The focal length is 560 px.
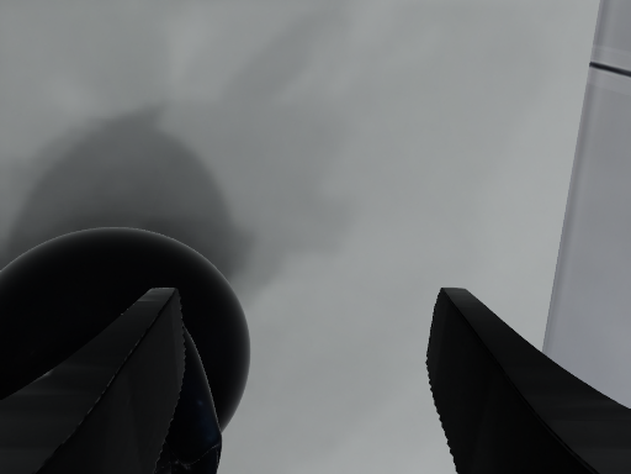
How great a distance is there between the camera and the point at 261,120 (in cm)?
29.5

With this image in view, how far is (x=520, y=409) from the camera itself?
8.0 cm

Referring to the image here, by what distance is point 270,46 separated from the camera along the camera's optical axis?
0.915 feet

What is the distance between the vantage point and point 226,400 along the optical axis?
26.3 centimetres

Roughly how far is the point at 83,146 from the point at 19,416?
0.216 m

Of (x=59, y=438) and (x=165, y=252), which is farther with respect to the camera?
(x=165, y=252)

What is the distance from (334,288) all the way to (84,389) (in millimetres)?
288

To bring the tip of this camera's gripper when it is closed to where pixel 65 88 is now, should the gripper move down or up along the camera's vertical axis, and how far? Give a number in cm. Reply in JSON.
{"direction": "up", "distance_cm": 8.6}

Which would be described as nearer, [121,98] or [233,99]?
[121,98]

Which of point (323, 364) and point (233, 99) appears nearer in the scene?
point (233, 99)

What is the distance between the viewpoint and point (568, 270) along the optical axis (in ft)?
1.459

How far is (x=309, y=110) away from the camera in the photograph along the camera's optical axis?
11.91 inches

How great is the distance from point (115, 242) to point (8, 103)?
78 millimetres

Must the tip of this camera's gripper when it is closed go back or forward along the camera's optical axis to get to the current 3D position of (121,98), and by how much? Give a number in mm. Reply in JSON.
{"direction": "forward", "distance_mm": 138}

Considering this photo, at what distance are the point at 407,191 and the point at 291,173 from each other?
8.1 cm

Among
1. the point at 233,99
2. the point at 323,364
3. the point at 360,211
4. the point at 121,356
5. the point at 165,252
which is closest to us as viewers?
the point at 121,356

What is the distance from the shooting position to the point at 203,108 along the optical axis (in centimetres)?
28.0

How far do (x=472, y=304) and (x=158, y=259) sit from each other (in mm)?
168

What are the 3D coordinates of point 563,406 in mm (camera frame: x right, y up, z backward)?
(35, -24, -78)

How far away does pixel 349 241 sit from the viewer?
353 mm

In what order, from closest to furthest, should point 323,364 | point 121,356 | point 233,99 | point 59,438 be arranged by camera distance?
1. point 59,438
2. point 121,356
3. point 233,99
4. point 323,364

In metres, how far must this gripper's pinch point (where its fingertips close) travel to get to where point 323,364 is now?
0.277

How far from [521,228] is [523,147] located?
0.214 feet

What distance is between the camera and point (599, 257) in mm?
410

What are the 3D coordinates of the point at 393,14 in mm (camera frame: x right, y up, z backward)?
(41, 117, -296)

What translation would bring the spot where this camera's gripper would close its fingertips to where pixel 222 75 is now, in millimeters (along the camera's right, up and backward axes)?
(-44, 98, -151)

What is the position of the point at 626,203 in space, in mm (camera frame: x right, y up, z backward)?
(208, 23, -375)
